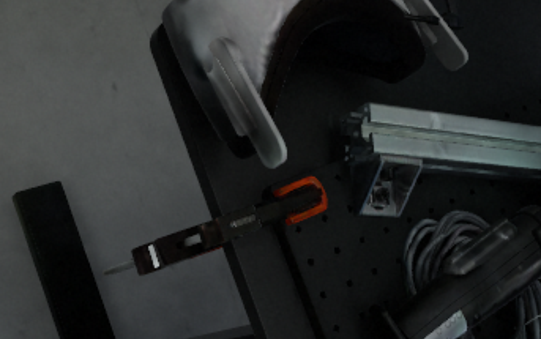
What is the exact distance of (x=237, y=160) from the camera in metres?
0.618

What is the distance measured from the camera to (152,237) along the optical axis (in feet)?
4.328

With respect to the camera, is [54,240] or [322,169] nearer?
[322,169]

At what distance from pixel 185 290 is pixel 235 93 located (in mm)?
830

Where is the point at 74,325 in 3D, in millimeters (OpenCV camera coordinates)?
(-272, 217, 1189)

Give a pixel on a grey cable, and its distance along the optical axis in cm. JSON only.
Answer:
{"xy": [540, 303], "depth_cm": 67.4}

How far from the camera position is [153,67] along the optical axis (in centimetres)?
139.5

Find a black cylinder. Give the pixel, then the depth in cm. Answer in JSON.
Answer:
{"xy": [537, 249], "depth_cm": 64.7}

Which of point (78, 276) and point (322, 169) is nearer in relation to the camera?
point (322, 169)

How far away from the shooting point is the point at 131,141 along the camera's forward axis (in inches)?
52.85

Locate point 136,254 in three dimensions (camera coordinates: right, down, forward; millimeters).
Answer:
(-102, 65, 649)

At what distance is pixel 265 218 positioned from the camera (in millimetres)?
566

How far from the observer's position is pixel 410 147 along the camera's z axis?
63.6 centimetres

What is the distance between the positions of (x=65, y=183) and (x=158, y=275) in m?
0.199

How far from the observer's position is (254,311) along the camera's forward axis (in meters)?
0.597

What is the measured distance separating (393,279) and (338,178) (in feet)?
0.288

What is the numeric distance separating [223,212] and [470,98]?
0.280m

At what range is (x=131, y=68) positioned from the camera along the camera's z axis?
4.509ft
